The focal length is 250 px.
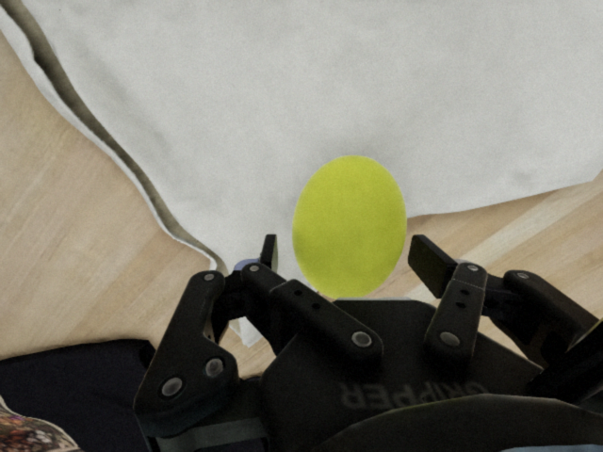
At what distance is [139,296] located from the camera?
9.42 inches

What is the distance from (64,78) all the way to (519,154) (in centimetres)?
31.0

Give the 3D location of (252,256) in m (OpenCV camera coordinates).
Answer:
(-0.040, 0.025, 0.200)

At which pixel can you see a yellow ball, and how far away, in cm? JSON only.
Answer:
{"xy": [365, 196], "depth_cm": 11.9}

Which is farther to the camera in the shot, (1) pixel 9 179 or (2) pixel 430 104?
(1) pixel 9 179

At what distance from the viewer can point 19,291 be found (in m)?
0.235

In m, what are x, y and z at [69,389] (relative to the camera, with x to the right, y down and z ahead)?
(-0.248, 0.175, 0.262)

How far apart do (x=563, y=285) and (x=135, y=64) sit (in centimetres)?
40.4

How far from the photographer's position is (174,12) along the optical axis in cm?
14.7

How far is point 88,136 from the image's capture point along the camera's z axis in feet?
0.538

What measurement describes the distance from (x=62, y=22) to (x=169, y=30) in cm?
5.9

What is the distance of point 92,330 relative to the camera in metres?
0.256

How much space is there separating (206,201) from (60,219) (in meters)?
0.133

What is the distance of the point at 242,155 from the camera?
0.591 ft

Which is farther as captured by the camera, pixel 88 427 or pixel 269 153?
pixel 88 427

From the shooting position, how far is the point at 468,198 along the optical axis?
18.0 centimetres

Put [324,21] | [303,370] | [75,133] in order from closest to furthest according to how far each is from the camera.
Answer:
[303,370]
[324,21]
[75,133]

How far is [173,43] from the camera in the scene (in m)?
0.153
